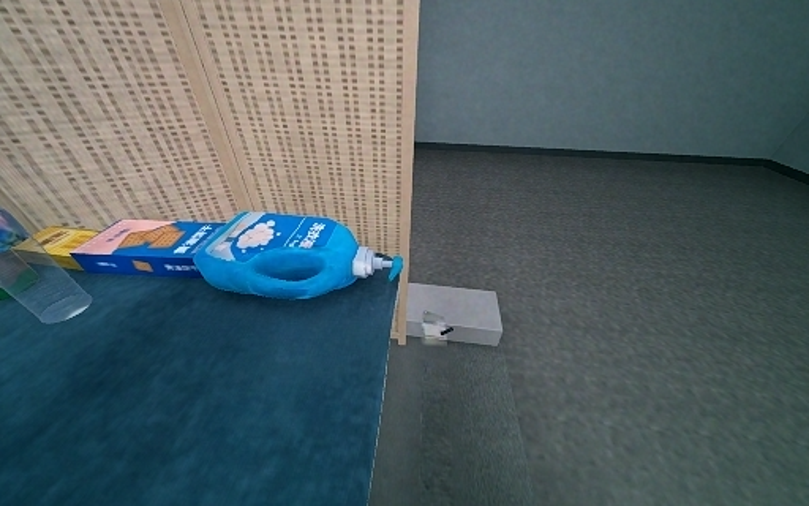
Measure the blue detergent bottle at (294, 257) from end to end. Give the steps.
Real size ≈ 20.5 cm
Edges: (199, 249), (352, 262)
Apparent size = √((352 − 199)² + (262 − 249)²) = 154 px
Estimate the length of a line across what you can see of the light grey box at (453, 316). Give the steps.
Real size ≈ 24.0 cm
Edges: (451, 339), (457, 288)
Apparent size = √((457 − 451)² + (339 − 288)²) = 51 px
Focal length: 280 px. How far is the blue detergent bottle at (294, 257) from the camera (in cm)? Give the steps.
Depth = focal length × real size / apparent size = 280 × 20.5 / 154 = 37.3 cm
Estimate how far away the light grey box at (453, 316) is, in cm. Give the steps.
Depth = focal length × real size / apparent size = 280 × 24.0 / 51 = 131.8 cm
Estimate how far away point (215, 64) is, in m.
0.62
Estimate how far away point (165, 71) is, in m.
0.60
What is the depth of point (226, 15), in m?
0.56
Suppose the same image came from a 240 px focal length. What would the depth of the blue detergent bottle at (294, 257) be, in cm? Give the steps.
Depth = focal length × real size / apparent size = 240 × 20.5 / 154 = 31.9 cm
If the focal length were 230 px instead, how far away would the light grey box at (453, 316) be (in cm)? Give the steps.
Depth = focal length × real size / apparent size = 230 × 24.0 / 51 = 108.2 cm
